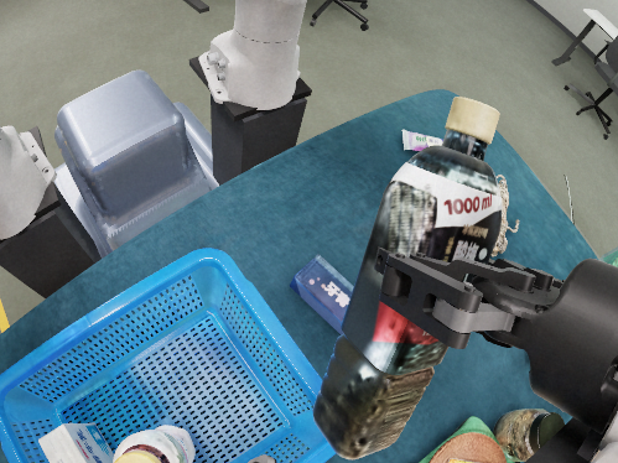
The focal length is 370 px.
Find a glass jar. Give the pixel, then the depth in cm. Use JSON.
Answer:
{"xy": [510, 432], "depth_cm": 40.9}

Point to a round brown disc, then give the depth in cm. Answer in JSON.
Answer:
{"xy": [487, 451], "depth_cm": 41.2}

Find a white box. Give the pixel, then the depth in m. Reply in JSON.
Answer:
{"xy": [77, 451], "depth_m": 0.267}

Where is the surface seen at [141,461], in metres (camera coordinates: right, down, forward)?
(-0.116, 0.152, 0.195)

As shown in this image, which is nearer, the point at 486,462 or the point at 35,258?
the point at 486,462

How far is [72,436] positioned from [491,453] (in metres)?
0.540

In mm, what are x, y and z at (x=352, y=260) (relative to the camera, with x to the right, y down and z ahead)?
(65, 43, 546)

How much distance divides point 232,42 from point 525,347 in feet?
2.018

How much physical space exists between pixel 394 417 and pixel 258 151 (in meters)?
0.611

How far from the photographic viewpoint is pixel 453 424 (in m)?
0.454

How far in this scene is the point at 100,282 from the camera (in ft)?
1.498

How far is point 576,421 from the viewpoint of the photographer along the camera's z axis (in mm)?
147

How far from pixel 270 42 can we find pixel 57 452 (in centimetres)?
61.6

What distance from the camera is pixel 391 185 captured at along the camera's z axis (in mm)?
221

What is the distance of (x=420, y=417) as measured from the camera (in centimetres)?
45.1

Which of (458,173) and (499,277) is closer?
(499,277)

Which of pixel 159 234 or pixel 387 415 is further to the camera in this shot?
pixel 159 234

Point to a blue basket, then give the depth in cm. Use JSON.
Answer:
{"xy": [11, 402], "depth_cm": 29.0}

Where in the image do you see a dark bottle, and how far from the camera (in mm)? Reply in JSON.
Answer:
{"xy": [396, 373], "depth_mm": 216}

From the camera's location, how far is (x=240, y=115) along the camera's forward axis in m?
0.631

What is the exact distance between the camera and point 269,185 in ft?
1.907

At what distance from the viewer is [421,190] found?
0.654 ft
